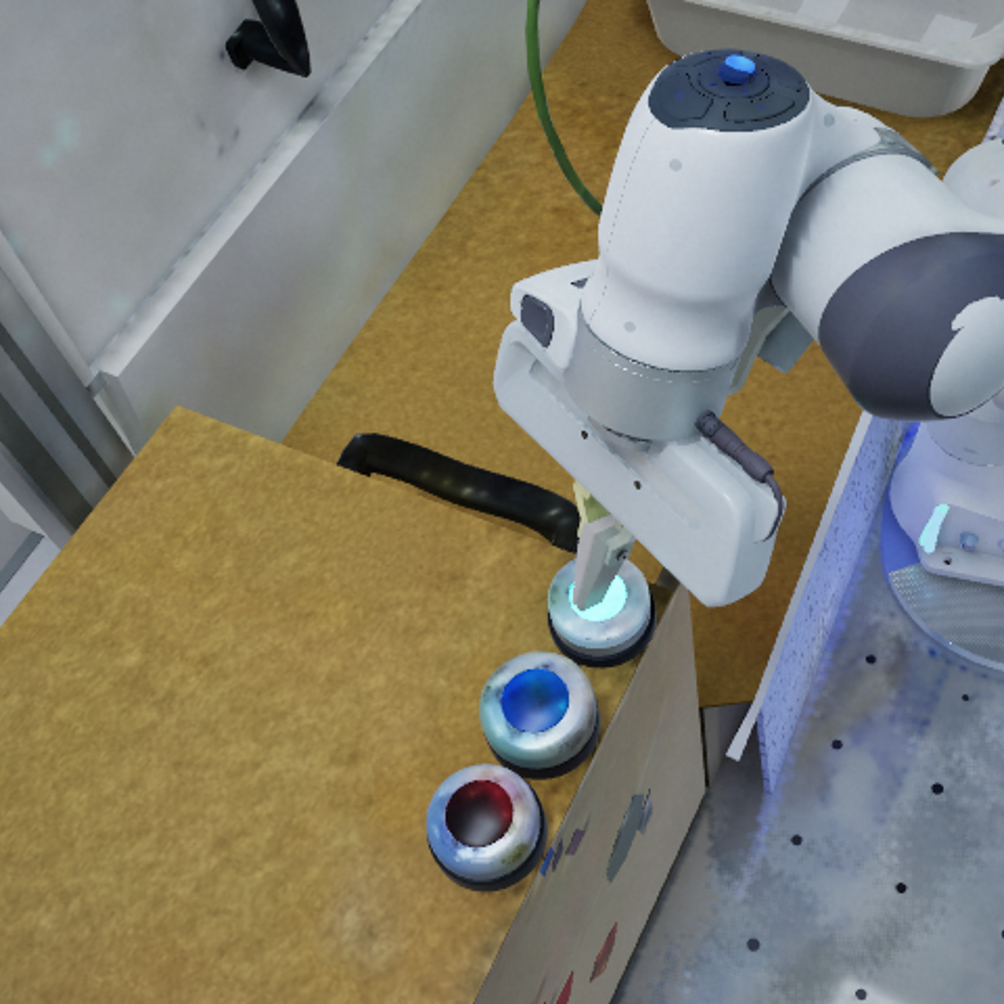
how wide the white button at column 496, row 866 is? Use a full sentence. The white button at column 496, row 866 is roughly 7.1 cm across.
how wide the round button at column 521, row 701 is? Use a full sentence. The round button at column 521, row 701 is roughly 4.0 cm across.
depth of the white button at column 496, row 866
Use a full sentence. Seen from the camera, the white button at column 496, row 866 lies at a depth of 76.3 cm.
If I drew a straight line from the white button at column 496, row 866 to the round button at column 521, row 701, how long would it be? Use a full sentence. The distance from the white button at column 496, row 866 to the round button at column 521, row 701 is 9.7 cm.
Can you tell how far the round button at column 521, row 701 is from the camera? Use a full sentence. The distance between the lens and the round button at column 521, row 701 is 80.5 cm.
